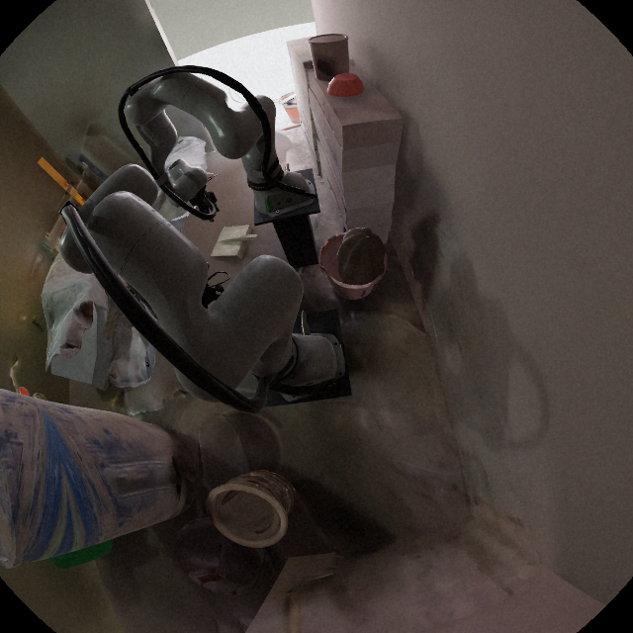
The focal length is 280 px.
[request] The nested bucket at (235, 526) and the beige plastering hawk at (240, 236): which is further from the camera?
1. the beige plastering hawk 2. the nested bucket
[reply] 1
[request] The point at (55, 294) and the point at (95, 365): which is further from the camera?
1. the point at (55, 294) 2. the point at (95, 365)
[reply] 2
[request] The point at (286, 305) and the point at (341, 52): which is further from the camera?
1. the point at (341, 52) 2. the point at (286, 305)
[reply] 1
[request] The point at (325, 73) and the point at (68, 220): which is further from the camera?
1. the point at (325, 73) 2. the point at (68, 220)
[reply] 1
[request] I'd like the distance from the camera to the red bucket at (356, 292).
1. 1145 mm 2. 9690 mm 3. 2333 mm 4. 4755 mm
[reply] 1
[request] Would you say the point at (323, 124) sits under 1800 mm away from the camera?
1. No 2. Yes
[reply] 2
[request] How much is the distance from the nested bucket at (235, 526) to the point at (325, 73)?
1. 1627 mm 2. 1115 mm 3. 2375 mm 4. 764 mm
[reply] 1
